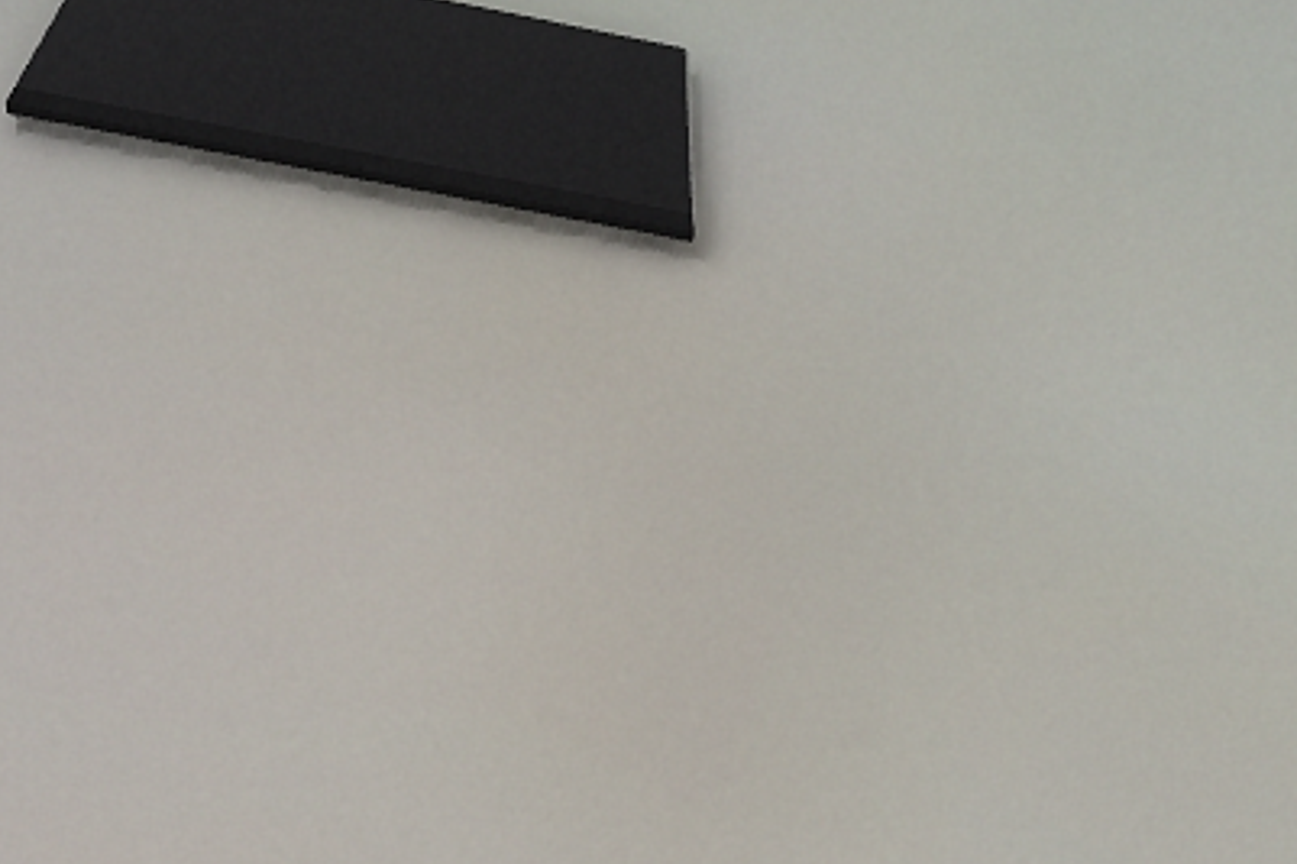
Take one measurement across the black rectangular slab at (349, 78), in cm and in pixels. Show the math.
Real size: about 15.8 cm
Edge pixels: (51, 23), (691, 143)
Apparent size = sqrt((691 - 51)^2 + (143 - 23)^2) = 651 px
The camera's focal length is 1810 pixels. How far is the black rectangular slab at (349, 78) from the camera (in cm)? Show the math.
Distance from the camera = focal length * real size / apparent size = 1810 * 15.8 / 651 = 43.9 cm
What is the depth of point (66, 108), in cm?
41.9
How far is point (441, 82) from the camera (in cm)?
44.3
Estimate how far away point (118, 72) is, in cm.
42.9
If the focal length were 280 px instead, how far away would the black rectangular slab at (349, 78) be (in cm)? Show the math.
Distance from the camera = focal length * real size / apparent size = 280 * 15.8 / 651 = 6.8 cm
